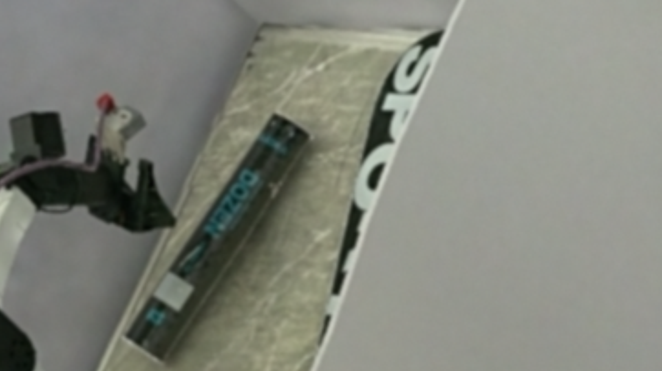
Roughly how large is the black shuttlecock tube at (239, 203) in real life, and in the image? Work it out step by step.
Actual size ≈ 39.0 cm
Edges: (141, 350), (295, 122)
Size in pixels = √((295 − 141)² + (350 − 122)²) = 275 px
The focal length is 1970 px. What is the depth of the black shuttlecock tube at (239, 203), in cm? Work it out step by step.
Distance = focal length × actual size / size in pixels = 1970 × 39.0 / 275 = 279.4 cm
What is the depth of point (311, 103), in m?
2.922
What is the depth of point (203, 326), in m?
2.808
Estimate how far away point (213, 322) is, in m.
2.802
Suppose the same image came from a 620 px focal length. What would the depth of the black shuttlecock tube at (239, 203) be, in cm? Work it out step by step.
Distance = focal length × actual size / size in pixels = 620 × 39.0 / 275 = 87.9 cm
